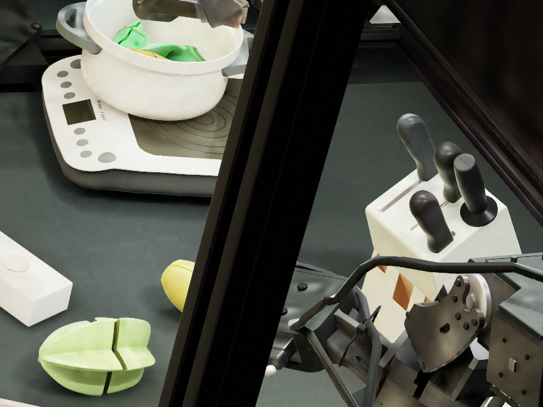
Find the distance between the knife @ (424, 206) and the camera. (in m)

1.57 meters

Calculate the distance from pixel (68, 180) to the knife @ (424, 206). (in m)

0.33 meters

Range to the sharpening steel @ (482, 215) (m)?

1.62 meters

Is it pixel (288, 238) or pixel (80, 238) that's farther from the camera?

pixel (80, 238)

depth of pixel (68, 180)
(in m)

1.79 meters

From this vantage point, how far off is pixel (467, 102) (m)?

1.98 meters

Please report the distance between the lens and pixel (57, 68). (in m)

1.86 meters

